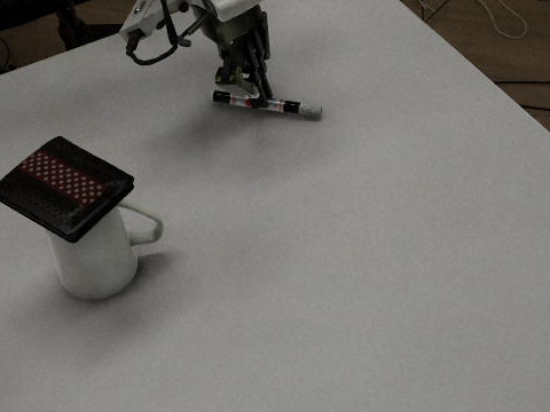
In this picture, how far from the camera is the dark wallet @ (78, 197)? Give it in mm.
826 mm
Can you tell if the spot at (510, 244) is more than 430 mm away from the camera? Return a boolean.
true
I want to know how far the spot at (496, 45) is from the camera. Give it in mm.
2310 mm
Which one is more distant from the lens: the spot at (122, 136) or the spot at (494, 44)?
the spot at (494, 44)
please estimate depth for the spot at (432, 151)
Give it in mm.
1051 mm
